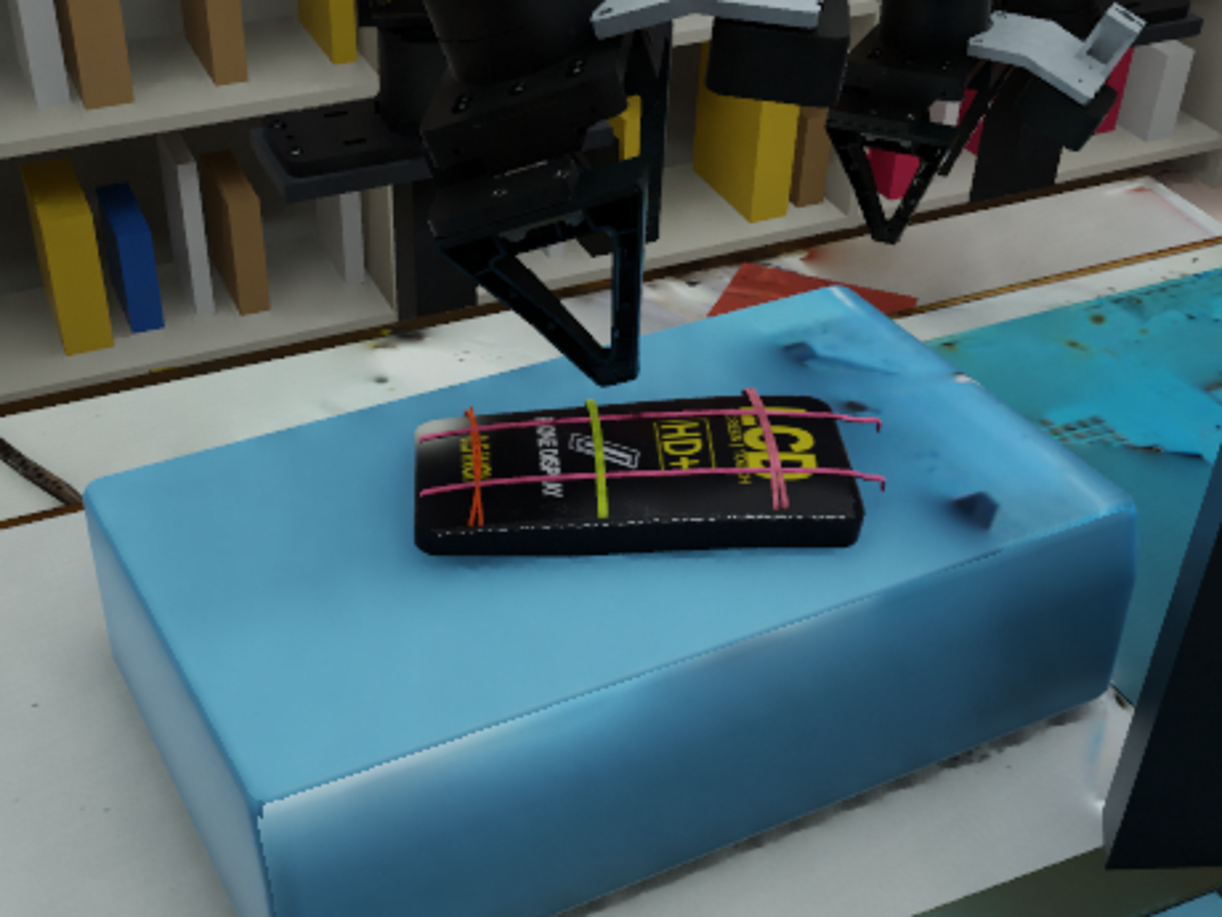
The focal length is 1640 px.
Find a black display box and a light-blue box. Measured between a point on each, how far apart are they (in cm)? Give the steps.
Black display box: pixel (800, 498), depth ~ 57.4 cm
Light-blue box: pixel (354, 718), depth ~ 50.8 cm
Gap in the image plane ~ 16.4 cm
Depth gap = 57.4 - 50.8 = 6.6 cm
Distance = sqrt(gap in the image plane**2 + depth gap**2) = sqrt(16.4**2 + 6.6**2) = 17.7 cm
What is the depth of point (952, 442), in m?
0.62
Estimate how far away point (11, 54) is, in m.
2.05
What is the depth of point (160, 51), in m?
2.05
